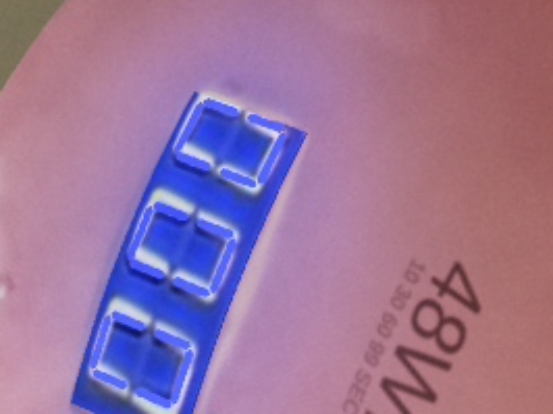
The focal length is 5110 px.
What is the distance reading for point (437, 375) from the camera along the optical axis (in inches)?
22.06

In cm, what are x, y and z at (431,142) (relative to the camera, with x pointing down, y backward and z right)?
(-0.7, -56.8, 1.7)

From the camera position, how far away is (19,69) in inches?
24.08

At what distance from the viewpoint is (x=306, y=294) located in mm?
569

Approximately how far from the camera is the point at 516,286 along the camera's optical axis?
55.9 centimetres

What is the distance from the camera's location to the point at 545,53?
0.568 meters

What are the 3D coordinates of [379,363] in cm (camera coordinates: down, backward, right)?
(1.7, -56.3, 1.1)

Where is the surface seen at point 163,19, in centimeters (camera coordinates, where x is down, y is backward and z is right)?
(-2.2, -59.7, -1.3)

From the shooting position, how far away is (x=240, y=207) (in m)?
0.577

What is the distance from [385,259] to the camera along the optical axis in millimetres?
566

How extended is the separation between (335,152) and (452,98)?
0.048 feet

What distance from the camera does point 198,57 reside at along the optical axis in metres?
0.590

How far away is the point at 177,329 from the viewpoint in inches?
22.74
